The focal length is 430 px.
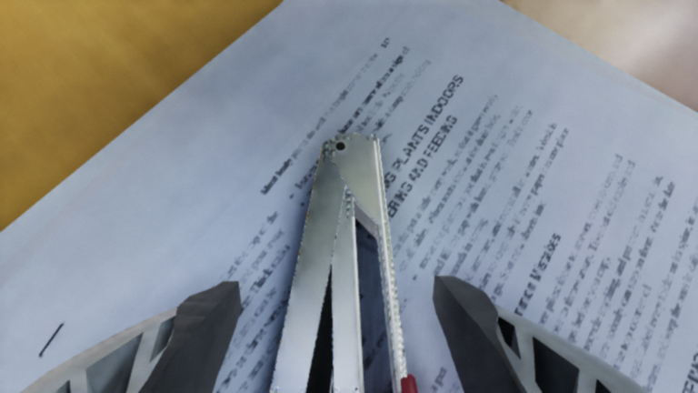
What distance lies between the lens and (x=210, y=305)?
0.294 ft

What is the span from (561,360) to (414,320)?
5.4 cm

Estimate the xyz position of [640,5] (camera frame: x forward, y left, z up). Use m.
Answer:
(0.172, -0.118, 0.077)

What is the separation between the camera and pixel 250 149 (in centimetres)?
14.4

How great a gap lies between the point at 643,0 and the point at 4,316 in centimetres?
25.2

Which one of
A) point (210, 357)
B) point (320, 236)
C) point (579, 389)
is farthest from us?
point (320, 236)

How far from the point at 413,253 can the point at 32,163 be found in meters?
0.13

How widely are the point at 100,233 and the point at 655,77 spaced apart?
20.1 cm

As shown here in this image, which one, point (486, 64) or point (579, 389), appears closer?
point (579, 389)

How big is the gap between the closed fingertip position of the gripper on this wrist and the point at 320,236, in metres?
0.02

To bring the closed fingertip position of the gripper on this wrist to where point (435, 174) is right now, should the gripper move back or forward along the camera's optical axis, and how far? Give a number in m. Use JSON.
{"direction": "forward", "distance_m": 0.034}

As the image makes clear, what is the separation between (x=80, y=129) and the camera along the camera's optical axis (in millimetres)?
149

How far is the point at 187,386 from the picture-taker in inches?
3.01

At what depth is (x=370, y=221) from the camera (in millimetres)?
133

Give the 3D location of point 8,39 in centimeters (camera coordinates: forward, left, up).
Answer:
(16.5, 13.2, 6.1)

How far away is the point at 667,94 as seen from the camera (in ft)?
0.51

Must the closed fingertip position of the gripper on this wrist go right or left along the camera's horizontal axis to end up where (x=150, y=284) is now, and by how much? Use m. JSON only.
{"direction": "left", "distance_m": 0.056}

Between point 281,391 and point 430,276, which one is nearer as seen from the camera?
point 281,391

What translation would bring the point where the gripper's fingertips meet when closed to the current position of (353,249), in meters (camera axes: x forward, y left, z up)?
(0.011, -0.004, 0.013)

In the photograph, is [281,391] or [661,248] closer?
[281,391]

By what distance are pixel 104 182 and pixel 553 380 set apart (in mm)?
138

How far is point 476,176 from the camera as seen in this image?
140mm

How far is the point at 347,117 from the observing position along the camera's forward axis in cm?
14.9

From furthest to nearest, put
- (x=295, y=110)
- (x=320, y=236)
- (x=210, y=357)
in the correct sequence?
1. (x=295, y=110)
2. (x=320, y=236)
3. (x=210, y=357)

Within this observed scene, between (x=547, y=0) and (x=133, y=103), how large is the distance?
0.17 metres

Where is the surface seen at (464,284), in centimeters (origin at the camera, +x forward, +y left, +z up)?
(9.9, -2.7, -2.0)

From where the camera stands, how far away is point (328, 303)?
11.2 cm
